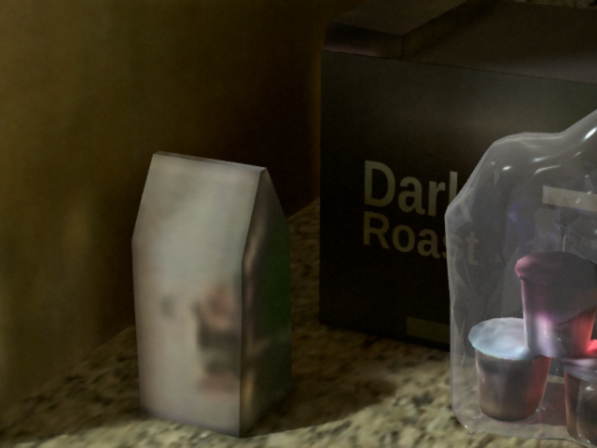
**I need to know if the white paper bag located at (241, 345) is closer than 2000 mm to the camera.**
yep

**depth from camera for the point at (373, 329)
Reply in plain English.**
The camera is 874 mm from the point at (373, 329).

**Give me the depth of the point at (367, 232). Reply in plain English.**
Maybe 854 mm.

**Let me know the depth of the point at (368, 203). Reply in plain English.**
About 846 mm.

**How far back from the lens is the point at (460, 53)? Reply in plain English.**
Its depth is about 820 mm.

